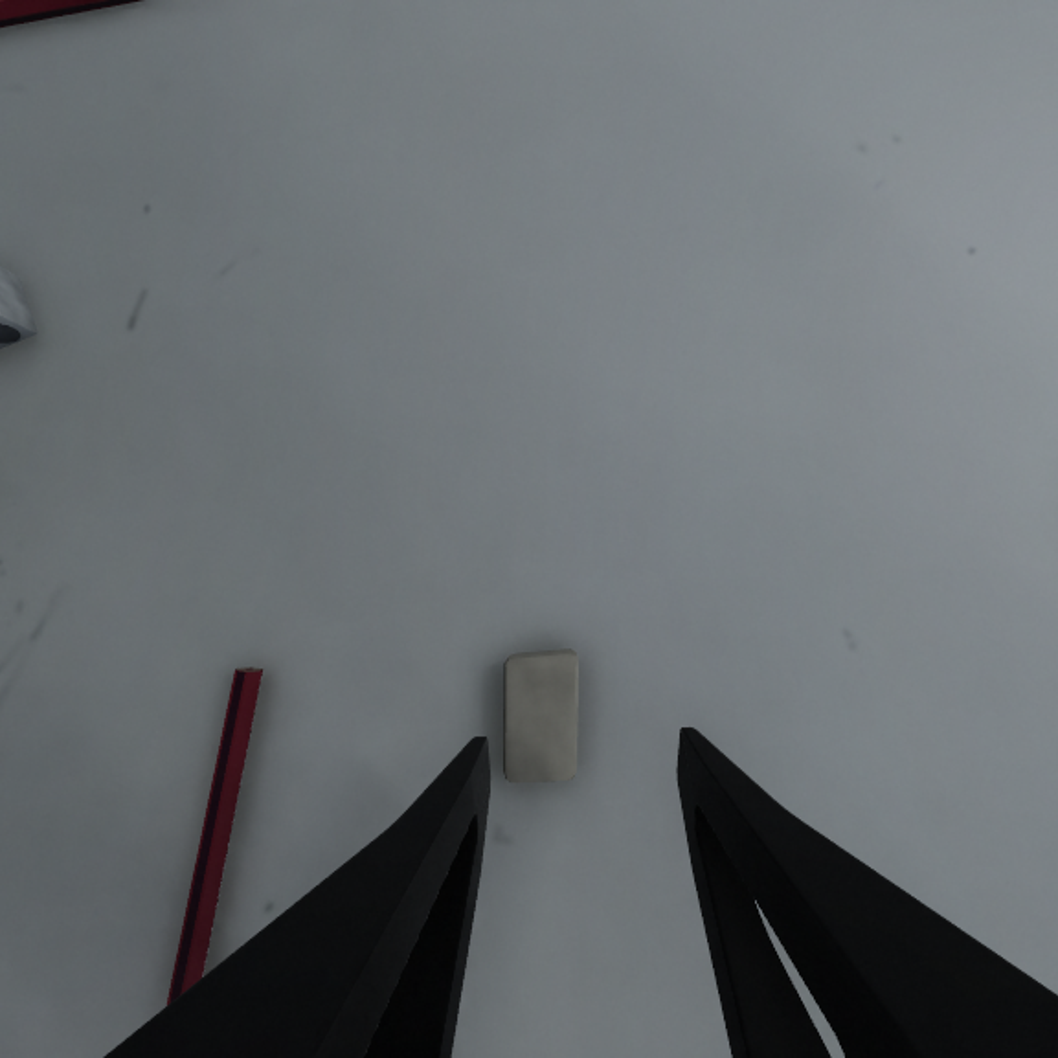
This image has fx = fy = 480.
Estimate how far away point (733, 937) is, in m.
0.08
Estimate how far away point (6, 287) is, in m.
0.17
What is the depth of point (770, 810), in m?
0.07
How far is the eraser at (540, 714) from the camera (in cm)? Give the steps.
Real span ≈ 3.8 cm
Opposite edges: (540, 650), (540, 782)
Span in pixels = 782 - 650 = 132 px
Distance = focal length · real span / span in pixels = 480 · 3.8 / 132 = 13.8 cm
